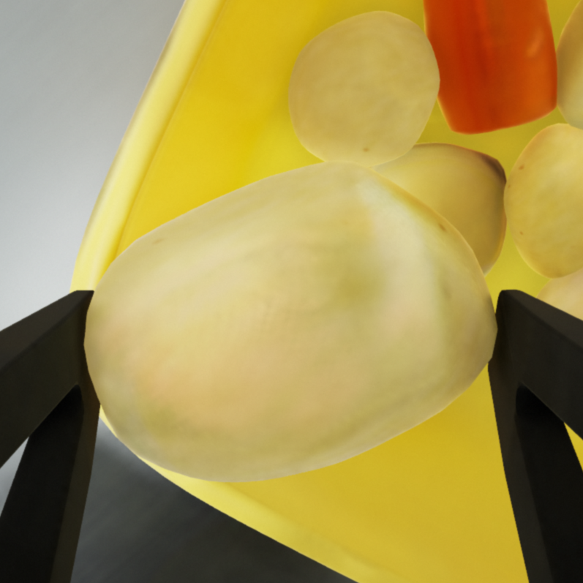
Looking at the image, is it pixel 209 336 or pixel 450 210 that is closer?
pixel 209 336

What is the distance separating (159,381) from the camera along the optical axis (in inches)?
4.20

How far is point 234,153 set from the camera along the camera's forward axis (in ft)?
0.787

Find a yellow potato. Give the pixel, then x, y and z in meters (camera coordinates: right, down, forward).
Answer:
[217,339], at (-0.009, 0.006, 0.103)

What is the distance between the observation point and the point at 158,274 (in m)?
0.108

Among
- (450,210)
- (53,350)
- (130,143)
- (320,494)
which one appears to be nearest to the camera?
(53,350)

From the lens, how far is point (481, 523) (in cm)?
22.9

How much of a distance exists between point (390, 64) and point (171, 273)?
0.131 metres

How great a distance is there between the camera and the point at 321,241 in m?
0.104

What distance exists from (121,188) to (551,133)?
0.416ft

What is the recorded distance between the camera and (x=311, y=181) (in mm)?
113

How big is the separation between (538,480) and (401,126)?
0.131m

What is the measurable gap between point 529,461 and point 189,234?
5.2 centimetres

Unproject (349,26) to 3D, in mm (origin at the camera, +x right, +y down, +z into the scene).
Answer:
(15, -67, 222)

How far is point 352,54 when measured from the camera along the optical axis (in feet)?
0.716

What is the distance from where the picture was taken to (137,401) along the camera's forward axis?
0.360 feet

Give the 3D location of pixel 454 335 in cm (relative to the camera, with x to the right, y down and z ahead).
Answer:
(2.1, 0.6, 11.1)

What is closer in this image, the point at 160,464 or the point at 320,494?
the point at 160,464
